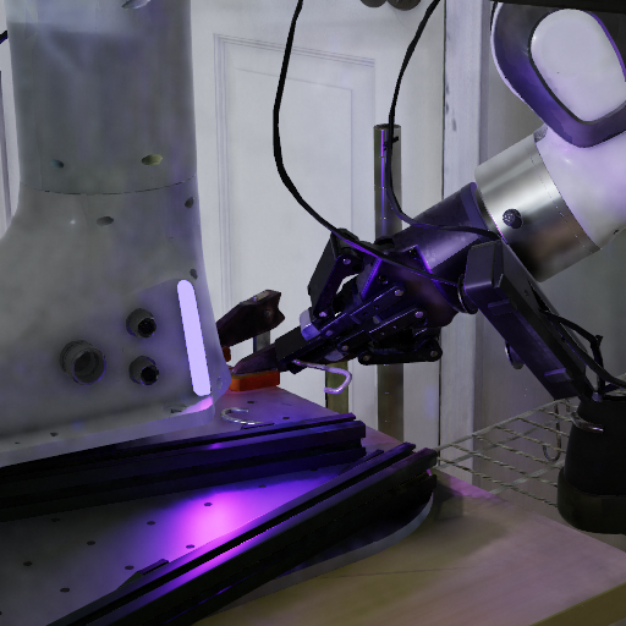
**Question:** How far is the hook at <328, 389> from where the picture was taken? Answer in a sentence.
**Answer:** The camera sees the hook at <328, 389> at a depth of 106.0 cm.

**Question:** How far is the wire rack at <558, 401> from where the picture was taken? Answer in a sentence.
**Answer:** The camera sees the wire rack at <558, 401> at a depth of 152.5 cm.

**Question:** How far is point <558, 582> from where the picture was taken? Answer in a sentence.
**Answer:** The camera sees point <558, 582> at a depth of 87.0 cm.

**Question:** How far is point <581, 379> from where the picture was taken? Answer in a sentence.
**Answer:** The camera sees point <581, 379> at a depth of 103.3 cm.

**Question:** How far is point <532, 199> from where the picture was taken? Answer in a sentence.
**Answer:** The camera sees point <532, 199> at a depth of 100.6 cm.

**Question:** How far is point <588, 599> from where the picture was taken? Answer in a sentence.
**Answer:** The camera sees point <588, 599> at a depth of 85.1 cm.

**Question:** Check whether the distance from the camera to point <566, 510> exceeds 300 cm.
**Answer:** No.

